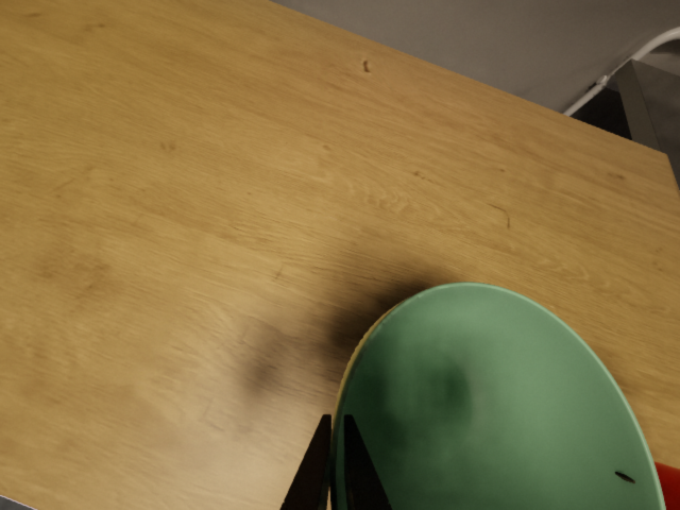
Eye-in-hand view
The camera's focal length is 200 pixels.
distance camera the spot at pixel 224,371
approximately 6.6 inches
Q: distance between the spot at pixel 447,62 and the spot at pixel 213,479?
approximately 38.3 inches
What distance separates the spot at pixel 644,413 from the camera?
approximately 7.8 inches
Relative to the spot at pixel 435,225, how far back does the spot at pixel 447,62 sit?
approximately 14.3 inches
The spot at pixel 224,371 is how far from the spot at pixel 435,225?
approximately 10.3 inches
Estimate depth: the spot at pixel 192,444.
approximately 5.9 inches
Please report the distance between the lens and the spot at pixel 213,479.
approximately 5.7 inches
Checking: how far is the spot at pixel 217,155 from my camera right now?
approximately 9.3 inches
